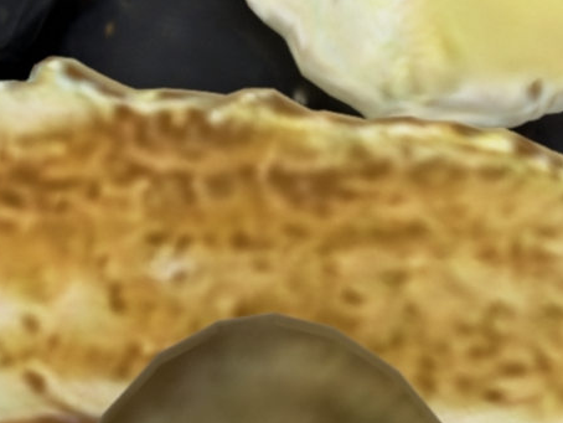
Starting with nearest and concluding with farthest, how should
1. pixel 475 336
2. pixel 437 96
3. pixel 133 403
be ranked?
1. pixel 133 403
2. pixel 475 336
3. pixel 437 96

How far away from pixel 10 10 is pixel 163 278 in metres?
0.074

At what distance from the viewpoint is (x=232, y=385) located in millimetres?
70

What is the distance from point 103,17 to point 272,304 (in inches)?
3.52

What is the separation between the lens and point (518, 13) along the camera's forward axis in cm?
12.6

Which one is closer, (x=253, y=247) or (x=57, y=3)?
(x=253, y=247)

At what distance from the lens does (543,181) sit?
0.105m

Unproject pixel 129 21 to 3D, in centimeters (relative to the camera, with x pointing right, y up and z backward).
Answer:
(-4.0, 5.0, -13.9)

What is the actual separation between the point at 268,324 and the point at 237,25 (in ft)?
0.307

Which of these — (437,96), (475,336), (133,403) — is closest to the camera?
(133,403)

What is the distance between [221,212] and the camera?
106 mm

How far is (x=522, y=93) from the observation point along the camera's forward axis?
4.89 inches

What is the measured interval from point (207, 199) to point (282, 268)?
0.020 m

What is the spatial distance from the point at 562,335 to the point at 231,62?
9.8 centimetres

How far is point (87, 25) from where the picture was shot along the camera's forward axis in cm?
13.9

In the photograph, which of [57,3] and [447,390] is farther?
[57,3]

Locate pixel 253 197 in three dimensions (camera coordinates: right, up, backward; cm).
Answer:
(-0.6, 0.3, -10.6)

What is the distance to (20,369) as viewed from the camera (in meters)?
0.103

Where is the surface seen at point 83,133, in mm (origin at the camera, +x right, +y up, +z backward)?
(-41, 16, -107)

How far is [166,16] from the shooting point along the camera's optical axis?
0.458 feet

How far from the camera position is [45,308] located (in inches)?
4.11

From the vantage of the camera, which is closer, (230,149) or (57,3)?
(230,149)

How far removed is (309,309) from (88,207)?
4.9 centimetres
